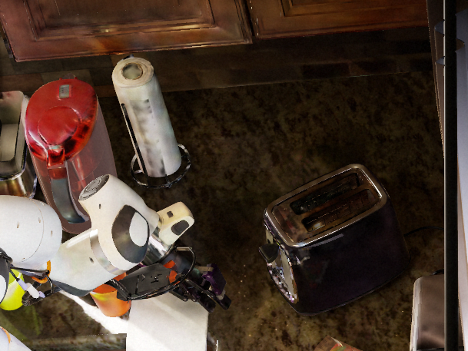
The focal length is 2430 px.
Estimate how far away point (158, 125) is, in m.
4.656
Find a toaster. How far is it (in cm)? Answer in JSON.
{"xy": [310, 259], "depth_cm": 438.2}
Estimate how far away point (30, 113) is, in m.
4.578
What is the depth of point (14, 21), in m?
4.235
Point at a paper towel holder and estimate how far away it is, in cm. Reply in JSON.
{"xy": [182, 157], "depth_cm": 479.4}
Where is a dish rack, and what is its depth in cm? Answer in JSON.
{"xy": [26, 176], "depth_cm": 471.8}
